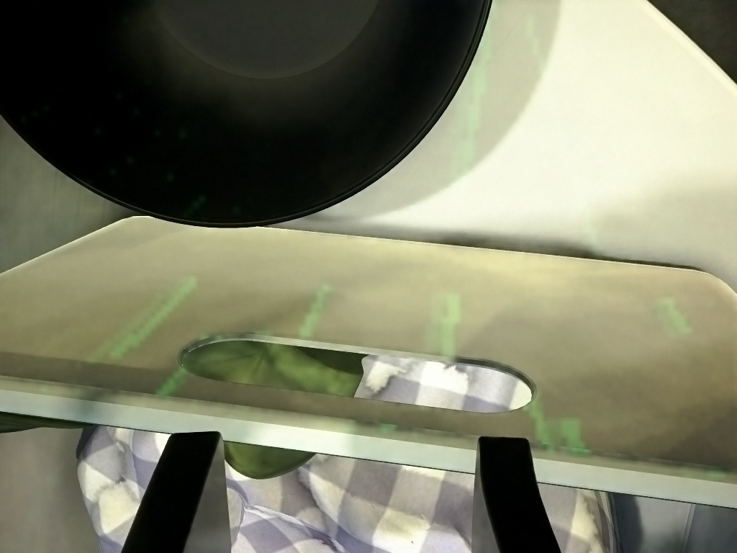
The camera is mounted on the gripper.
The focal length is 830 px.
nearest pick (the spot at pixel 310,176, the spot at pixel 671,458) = The spot at pixel 671,458.
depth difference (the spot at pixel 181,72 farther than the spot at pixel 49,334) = 8.9 cm.
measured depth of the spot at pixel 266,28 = 30.1 cm.
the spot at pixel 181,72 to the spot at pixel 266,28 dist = 3.6 cm.
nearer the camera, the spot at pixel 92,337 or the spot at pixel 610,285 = The spot at pixel 92,337.
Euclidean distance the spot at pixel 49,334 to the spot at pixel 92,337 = 1.1 cm.
